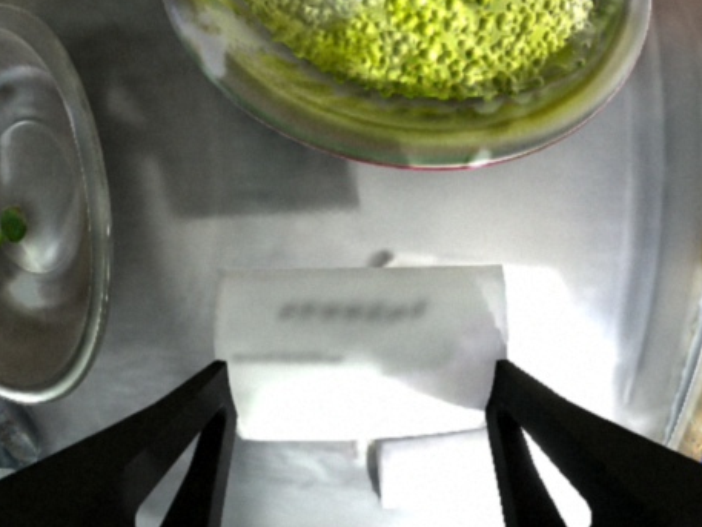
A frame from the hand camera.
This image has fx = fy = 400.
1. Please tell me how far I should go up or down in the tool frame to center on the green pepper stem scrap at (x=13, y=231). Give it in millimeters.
Up by 20 mm
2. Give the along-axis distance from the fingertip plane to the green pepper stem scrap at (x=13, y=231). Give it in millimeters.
59 mm
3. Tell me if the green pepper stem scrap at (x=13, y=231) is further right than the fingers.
No
